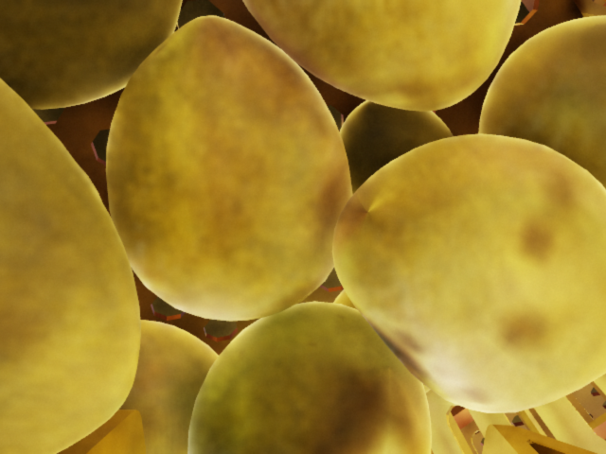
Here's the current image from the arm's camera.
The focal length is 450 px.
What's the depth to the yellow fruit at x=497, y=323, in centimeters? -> 6.4 centimeters
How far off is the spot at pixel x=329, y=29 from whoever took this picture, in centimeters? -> 6.3 centimeters
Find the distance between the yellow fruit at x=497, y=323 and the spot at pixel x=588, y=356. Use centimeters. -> 1.6 centimeters
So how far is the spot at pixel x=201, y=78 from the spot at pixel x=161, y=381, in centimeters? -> 7.7 centimeters
